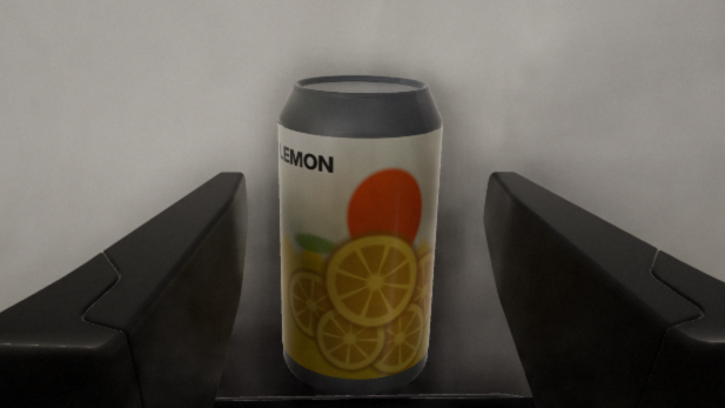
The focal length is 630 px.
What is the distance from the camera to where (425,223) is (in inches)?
4.16

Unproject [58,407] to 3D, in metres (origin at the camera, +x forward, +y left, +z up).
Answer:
(0.047, 0.023, -0.015)

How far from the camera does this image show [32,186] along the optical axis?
0.124m

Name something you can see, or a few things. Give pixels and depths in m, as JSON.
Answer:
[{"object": "small can", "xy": [351, 182], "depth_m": 0.097}]

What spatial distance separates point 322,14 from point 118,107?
0.141 feet

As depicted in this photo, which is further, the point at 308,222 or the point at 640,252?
the point at 308,222

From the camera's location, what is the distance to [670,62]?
0.403 ft

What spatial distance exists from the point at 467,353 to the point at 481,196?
3.7 centimetres

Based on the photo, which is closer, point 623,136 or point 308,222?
point 308,222

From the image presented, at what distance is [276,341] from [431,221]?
0.051 meters

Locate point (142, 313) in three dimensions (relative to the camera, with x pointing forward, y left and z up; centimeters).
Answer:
(6.2, 2.2, -1.1)

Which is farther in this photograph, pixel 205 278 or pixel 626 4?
pixel 626 4

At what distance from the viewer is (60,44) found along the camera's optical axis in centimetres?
11.5

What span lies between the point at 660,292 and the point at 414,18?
70 mm

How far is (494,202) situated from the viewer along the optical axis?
0.347ft

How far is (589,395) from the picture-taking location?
77 millimetres

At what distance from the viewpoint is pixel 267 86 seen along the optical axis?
12.0 centimetres

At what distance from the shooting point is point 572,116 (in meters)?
0.125
